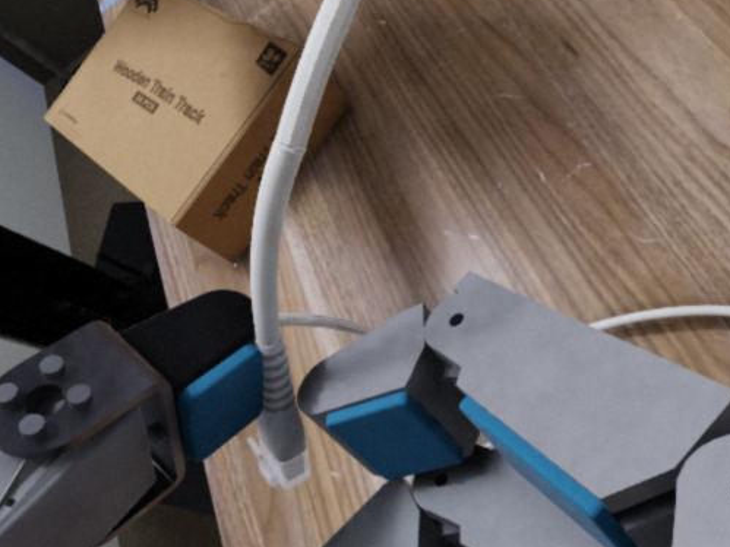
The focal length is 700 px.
Prompt: Pixel (511,108) and pixel (657,427): distance? Answer in m.
Response: 0.379m.

Prompt: What is the distance between the camera and pixel (657,427)? Answer in m.
Response: 0.093m.

Prompt: Find the distance between pixel (511,108) and the camera. Answer in m.
Response: 0.447m.

Prompt: Please tell me the depth of pixel (284,492) as seen from the camera. Answer in m.
Response: 0.428m.

Prompt: What's the distance to pixel (613,348) from the camera position? Answer in m.
Response: 0.105m.

Prompt: Find the distance between pixel (141,470) and the camera. Answer in m.
Response: 0.129m.

Prompt: How much farther from the viewer is pixel (149,414) than pixel (47,511)? Answer in m.
Response: 0.023m.

Prompt: Could you tell me how far apart pixel (284,492) and pixel (141,470) really are? Answer in m.
Response: 0.315m.

